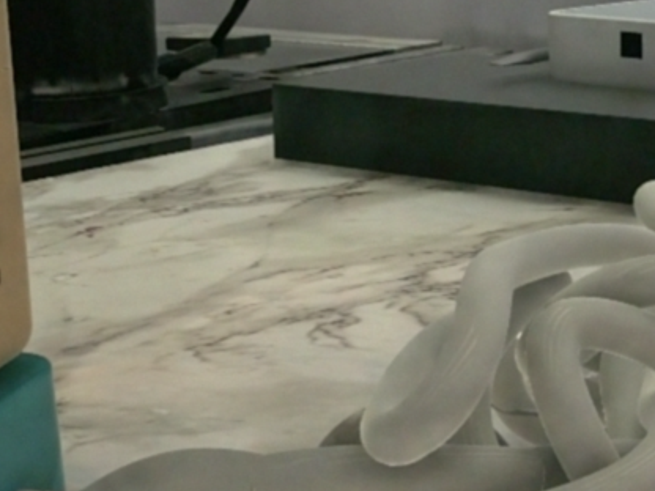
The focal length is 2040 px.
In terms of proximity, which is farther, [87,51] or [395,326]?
[87,51]

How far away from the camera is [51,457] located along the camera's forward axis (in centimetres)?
29.4

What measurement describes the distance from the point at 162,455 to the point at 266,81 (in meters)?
0.561

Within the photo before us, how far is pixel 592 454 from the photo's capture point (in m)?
0.256

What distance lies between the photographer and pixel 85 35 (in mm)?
739

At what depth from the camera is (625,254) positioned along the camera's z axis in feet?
1.072

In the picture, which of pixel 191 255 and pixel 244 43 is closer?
pixel 191 255

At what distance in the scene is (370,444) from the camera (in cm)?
24.4

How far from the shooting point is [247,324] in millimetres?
467

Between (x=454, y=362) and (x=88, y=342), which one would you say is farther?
(x=88, y=342)

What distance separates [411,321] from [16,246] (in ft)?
0.618

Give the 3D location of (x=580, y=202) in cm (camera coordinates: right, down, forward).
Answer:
(7.4, -1.3, 60.2)

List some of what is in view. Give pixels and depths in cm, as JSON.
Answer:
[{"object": "dark network switch", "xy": [521, 106], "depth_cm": 60.9}]

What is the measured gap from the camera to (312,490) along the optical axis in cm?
25.9

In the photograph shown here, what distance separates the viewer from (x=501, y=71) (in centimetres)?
69.0

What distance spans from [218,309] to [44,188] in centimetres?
17.7

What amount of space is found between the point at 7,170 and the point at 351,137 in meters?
0.372

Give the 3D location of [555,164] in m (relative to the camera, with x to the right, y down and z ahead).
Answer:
(0.067, -0.024, 0.603)
